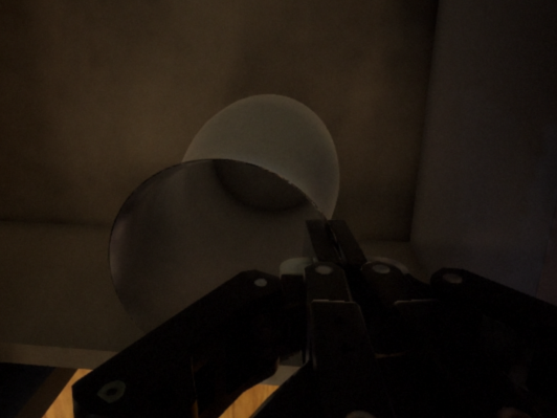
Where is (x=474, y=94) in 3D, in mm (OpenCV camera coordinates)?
(95, -55, 218)

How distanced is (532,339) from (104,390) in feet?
0.32

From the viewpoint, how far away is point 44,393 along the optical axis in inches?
10.07

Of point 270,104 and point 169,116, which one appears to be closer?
point 270,104

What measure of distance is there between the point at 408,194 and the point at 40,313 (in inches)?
10.05

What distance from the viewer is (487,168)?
0.655 ft

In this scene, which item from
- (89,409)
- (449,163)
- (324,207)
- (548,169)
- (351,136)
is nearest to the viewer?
(89,409)

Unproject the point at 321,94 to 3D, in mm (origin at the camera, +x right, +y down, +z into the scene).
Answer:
(31, -81, 316)

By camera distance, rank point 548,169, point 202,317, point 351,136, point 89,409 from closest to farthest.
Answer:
1. point 89,409
2. point 202,317
3. point 548,169
4. point 351,136

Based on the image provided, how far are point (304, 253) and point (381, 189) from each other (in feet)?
0.59

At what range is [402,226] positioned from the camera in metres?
0.34

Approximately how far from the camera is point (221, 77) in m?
0.32

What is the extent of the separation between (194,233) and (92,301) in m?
0.08

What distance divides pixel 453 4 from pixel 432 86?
0.178 feet

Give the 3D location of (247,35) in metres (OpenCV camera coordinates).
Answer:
(-0.021, -0.120, 0.306)

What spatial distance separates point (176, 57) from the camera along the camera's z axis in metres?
0.32

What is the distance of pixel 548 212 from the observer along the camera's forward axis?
0.15m

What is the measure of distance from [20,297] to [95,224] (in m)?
0.11

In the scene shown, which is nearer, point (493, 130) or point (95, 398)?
point (95, 398)

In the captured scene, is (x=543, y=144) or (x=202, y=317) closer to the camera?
(x=202, y=317)

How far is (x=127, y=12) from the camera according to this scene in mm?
307

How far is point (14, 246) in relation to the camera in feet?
1.07

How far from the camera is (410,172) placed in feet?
1.08
